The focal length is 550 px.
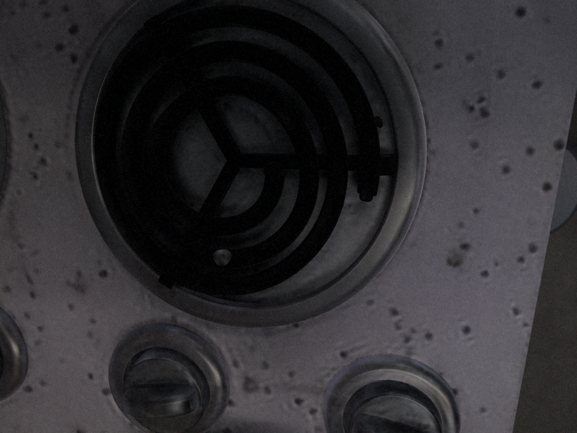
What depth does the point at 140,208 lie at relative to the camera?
201 millimetres

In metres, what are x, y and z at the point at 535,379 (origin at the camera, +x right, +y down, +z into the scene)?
(0.375, 0.247, 0.836)

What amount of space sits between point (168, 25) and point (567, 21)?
132mm

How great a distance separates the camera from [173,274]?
0.206 metres

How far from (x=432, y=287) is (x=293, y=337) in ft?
0.194

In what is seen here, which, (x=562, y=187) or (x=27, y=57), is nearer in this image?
(x=27, y=57)

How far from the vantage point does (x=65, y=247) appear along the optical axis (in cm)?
23.4

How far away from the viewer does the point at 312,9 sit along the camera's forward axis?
180 mm

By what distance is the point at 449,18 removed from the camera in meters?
0.185

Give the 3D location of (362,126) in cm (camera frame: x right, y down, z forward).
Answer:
(2.4, -3.0, 18.1)

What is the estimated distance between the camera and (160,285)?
21.4 centimetres

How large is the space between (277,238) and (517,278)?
9.0cm

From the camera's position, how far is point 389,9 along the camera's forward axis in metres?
0.188

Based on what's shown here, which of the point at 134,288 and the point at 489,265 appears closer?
the point at 489,265

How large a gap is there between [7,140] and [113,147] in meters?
0.057

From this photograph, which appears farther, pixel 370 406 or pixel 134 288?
pixel 134 288

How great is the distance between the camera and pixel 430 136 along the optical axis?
0.642 feet

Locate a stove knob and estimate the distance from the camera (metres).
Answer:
(163,386), 0.227 metres
